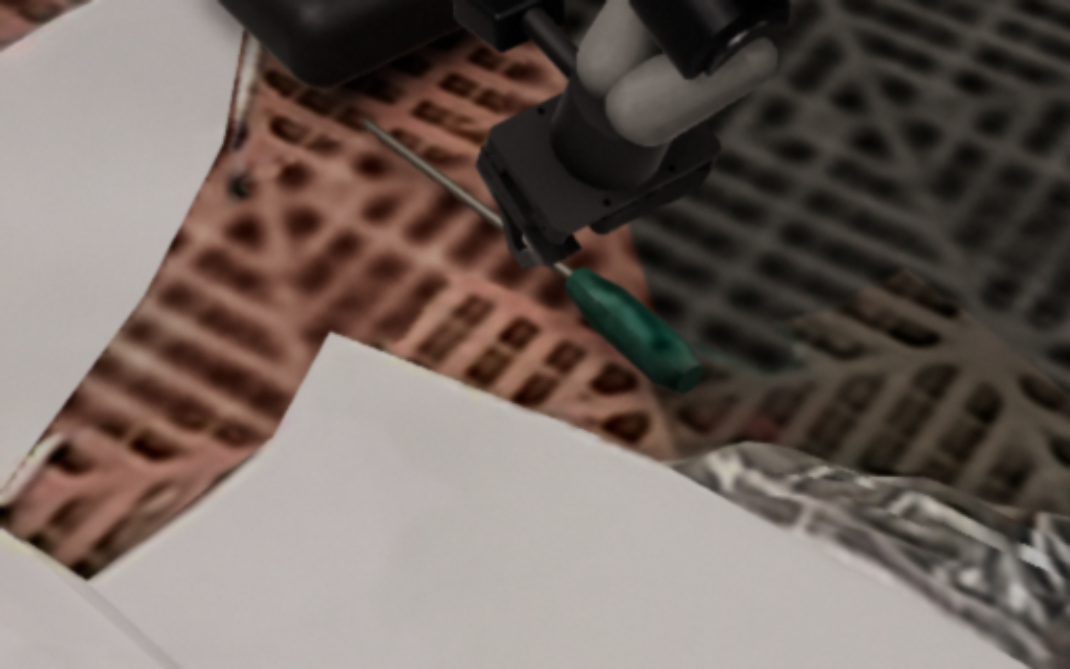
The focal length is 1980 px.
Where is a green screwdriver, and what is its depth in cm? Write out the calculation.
Pixel: (598, 304)
Endpoints: (609, 342), (642, 303)
Span in pixels = √((642 − 609)² + (342 − 303)²) = 51 px
Physical span ≈ 2.9 cm
Distance = focal length × physical span / span in pixels = 1980 × 2.9 / 51 = 112.6 cm
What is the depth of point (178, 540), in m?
1.03
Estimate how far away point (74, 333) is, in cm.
113.9
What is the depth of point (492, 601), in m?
0.98
